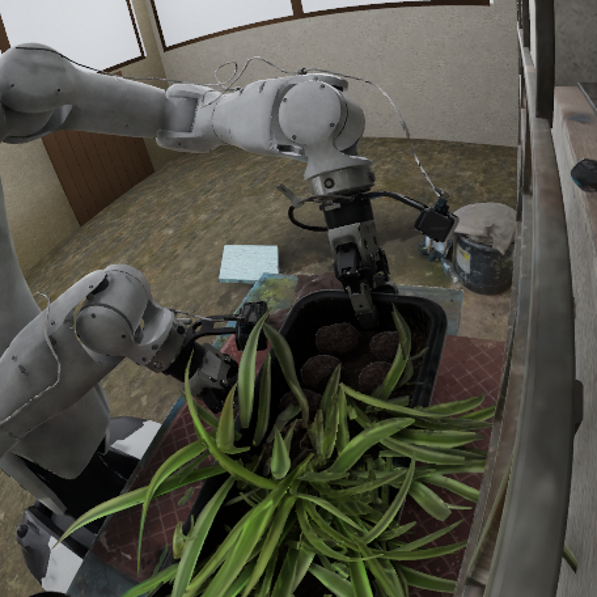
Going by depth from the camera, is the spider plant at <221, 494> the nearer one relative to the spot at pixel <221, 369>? yes
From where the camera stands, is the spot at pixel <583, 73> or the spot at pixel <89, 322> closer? the spot at pixel <89, 322>
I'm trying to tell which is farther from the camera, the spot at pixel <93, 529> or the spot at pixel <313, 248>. the spot at pixel <313, 248>
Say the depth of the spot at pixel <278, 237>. 2528 mm
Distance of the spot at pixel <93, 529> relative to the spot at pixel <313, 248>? 1804 mm
